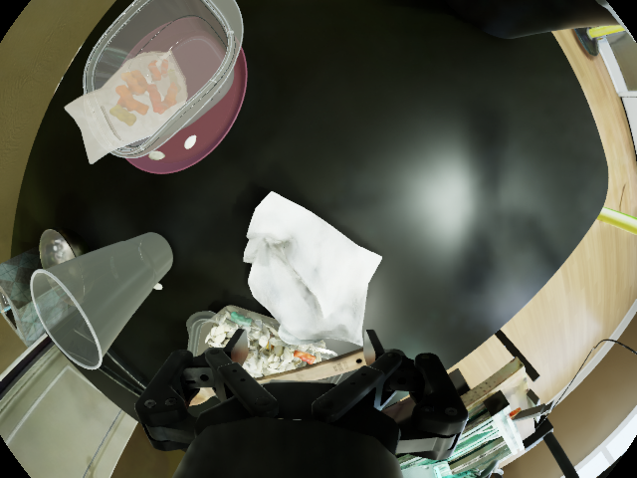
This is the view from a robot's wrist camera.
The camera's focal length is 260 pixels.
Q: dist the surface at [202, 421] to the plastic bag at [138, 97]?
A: 10.1 inches.
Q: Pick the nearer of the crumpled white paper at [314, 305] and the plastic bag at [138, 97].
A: The plastic bag.
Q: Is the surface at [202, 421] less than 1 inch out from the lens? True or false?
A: False.
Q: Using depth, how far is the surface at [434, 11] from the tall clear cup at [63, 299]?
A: 20.4 inches.
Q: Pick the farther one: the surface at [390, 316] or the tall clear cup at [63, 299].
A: The surface at [390, 316].
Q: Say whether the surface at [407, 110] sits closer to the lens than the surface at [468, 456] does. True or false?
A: True.
